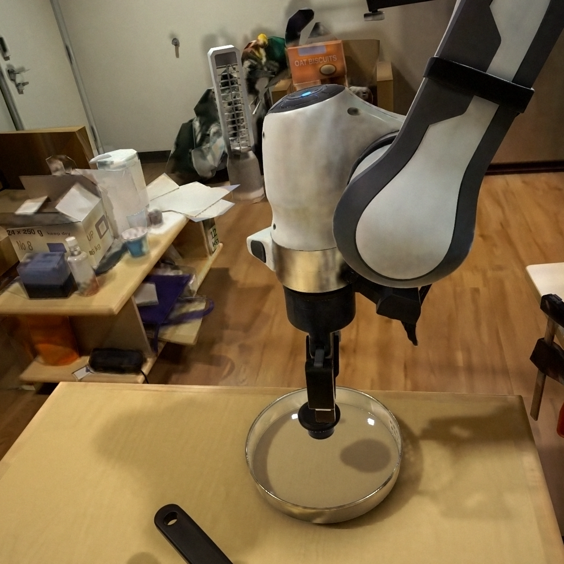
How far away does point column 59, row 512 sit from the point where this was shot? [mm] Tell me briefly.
Close to 689 mm.
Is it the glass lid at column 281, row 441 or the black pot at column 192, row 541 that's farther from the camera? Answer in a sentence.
The glass lid is the farther one.
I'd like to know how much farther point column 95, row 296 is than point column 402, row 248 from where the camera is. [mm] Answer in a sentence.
Depth difference is 1450 mm.
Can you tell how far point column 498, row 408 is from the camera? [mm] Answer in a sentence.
It's about 743 mm away.
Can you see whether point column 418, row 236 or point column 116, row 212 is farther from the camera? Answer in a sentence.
Point column 116, row 212 is more distant.
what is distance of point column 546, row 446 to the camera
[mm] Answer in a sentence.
The camera is 1593 mm from point column 546, row 446.
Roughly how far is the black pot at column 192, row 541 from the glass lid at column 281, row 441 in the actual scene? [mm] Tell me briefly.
roughly 185 mm
